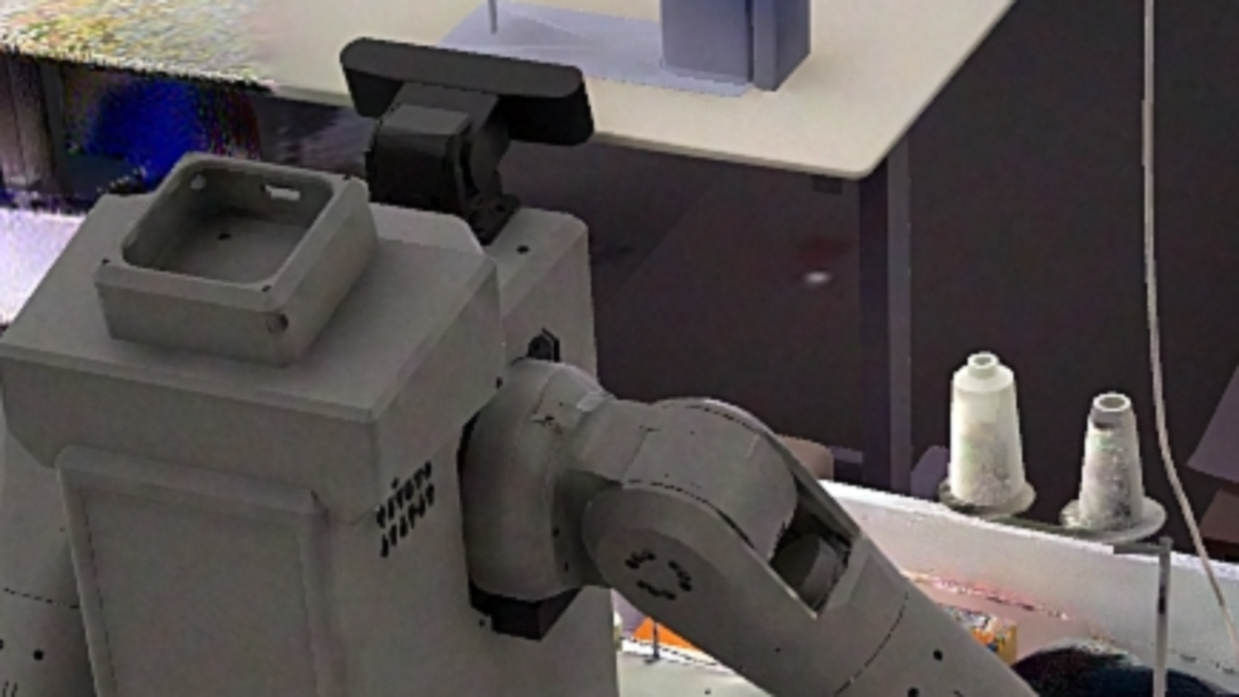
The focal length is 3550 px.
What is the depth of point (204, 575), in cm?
214.3
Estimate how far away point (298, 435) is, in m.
2.057
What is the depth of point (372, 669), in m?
2.179
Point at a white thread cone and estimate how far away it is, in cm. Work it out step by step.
Position in the image: (1109, 449)
Edges: (1111, 394), (1111, 530)
Size in pixels = 530 - 394 = 136 px
Real size ≈ 11.6 cm
Distance = focal length × real size / size in pixels = 3550 × 11.6 / 136 = 302.8 cm
